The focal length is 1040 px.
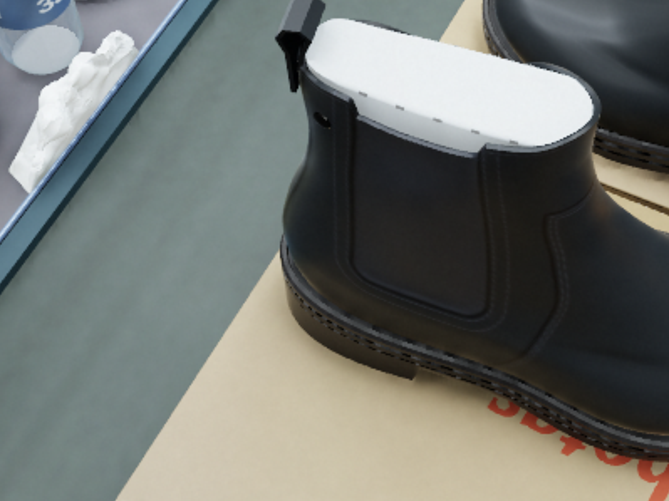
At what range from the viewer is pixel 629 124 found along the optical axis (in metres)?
0.498

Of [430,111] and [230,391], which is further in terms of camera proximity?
[230,391]

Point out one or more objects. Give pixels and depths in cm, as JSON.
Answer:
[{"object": "black boot", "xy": [591, 310], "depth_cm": 39.8}]

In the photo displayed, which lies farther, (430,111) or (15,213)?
(15,213)

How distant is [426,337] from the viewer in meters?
0.429

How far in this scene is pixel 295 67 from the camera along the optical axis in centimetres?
37.5

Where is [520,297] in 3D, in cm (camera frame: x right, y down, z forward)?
(7.1, 1.8, 39.8)

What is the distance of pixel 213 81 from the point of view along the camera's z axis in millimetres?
722

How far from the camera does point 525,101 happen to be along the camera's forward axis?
1.148ft

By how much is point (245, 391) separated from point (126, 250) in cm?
22.0

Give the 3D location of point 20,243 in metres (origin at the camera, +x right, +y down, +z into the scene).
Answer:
(-0.188, -0.005, 0.647)

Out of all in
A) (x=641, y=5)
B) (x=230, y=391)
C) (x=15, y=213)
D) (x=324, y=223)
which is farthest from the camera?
(x=15, y=213)

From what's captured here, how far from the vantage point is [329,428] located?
45.1cm

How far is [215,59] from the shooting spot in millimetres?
733

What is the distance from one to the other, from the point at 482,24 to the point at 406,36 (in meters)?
0.217

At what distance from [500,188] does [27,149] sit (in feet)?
1.304

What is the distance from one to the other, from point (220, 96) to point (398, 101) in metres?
0.376

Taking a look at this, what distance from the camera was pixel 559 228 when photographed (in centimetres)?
36.9
